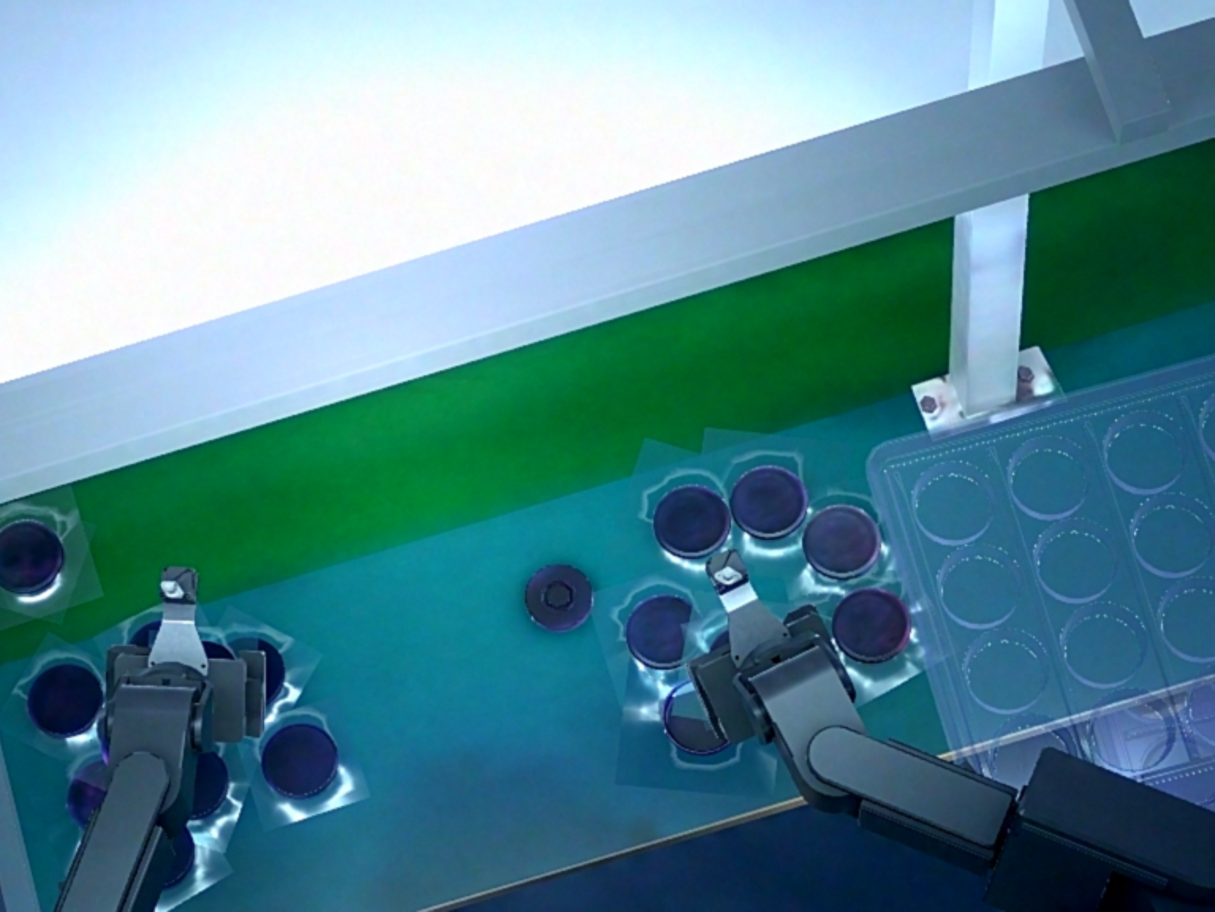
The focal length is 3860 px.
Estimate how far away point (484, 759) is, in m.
3.094
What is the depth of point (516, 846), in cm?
306.7
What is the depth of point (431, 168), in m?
2.760
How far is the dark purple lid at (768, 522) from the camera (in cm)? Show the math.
Physical size ≈ 12.1 cm
Endpoints: (763, 576), (778, 435)
Size in the image = √((778 − 763)² + (576 − 435)²) = 142 px
Distance from the camera = focal length × physical size / size in the image = 3860 × 12.1 / 142 = 328.9 cm
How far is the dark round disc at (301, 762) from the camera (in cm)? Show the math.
Physical size ≈ 8.9 cm
Endpoints: (248, 780), (354, 745)
Size in the image = √((354 − 248)² + (780 − 745)²) = 112 px
Distance from the camera = focal length × physical size / size in the image = 3860 × 8.9 / 112 = 306.7 cm
